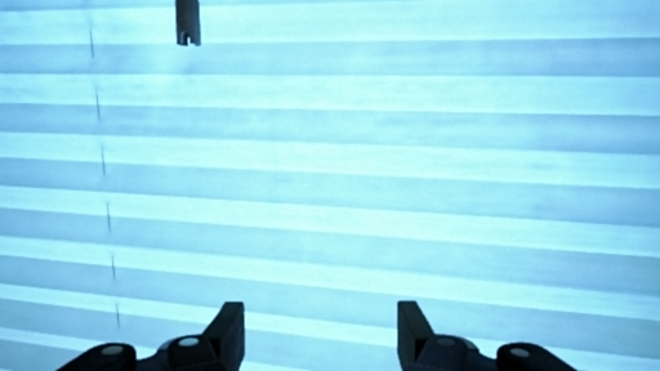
The camera's distance to point (111, 369) comes out to 11.1 cm.
The straight-line distance between point (221, 358) and point (518, 360) is 8.3 cm.
In camera coordinates, point (221, 358) has a depth of 13.4 cm.
The depth at point (398, 304) is 16.5 cm.
The photo places point (518, 360) at a depth of 11.4 cm.
By my estimate, point (538, 352) is 11.8 cm from the camera.
The estimated depth of point (449, 354) from the camera is 11.8 cm.
